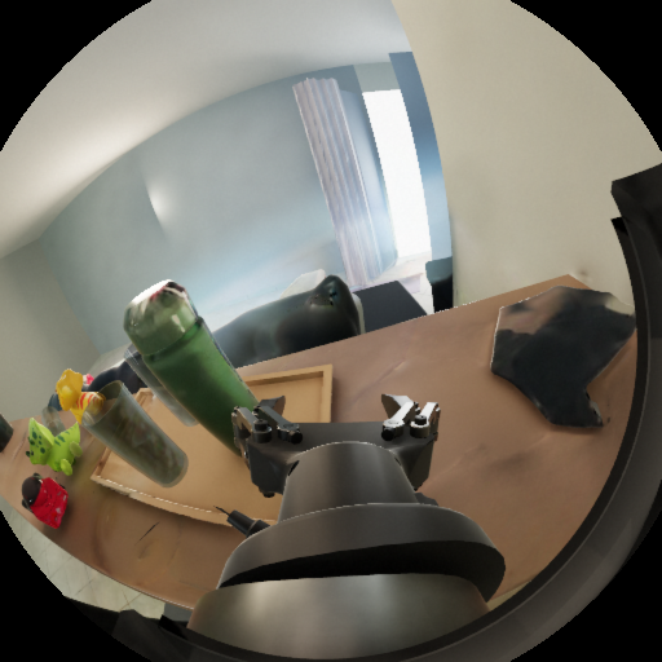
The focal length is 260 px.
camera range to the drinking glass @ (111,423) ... 18.0 cm.
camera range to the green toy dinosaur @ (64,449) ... 28.0 cm.
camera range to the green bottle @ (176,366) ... 17.8 cm.
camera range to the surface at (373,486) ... 6.0 cm.
